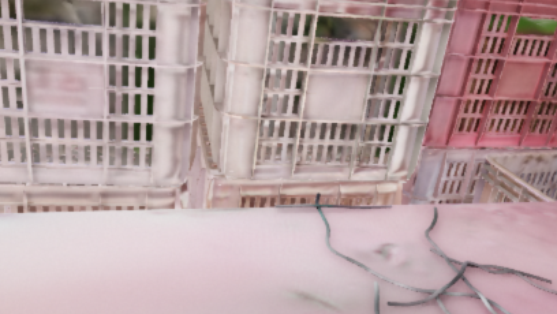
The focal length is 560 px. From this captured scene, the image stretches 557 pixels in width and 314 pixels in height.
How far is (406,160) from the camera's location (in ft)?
2.949

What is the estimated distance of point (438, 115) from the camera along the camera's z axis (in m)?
1.032

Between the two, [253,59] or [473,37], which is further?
[473,37]

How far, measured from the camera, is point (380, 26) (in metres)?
0.780

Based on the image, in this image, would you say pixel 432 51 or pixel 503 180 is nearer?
pixel 432 51

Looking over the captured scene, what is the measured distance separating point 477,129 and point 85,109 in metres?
0.712

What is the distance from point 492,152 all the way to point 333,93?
43.5 cm

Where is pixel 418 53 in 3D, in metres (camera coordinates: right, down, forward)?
(0.202, -0.149, 0.819)

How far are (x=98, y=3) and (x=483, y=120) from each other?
71.2 centimetres

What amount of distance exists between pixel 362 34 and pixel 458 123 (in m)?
0.347

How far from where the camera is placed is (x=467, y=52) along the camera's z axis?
98.6cm

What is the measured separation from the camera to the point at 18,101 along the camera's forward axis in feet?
2.418

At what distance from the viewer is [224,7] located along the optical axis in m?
0.772

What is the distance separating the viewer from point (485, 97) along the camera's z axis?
1.029 metres

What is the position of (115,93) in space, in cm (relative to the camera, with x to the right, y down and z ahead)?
(-21.6, -8.4, 74.4)

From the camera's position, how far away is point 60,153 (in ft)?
2.535

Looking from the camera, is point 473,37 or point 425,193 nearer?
point 473,37
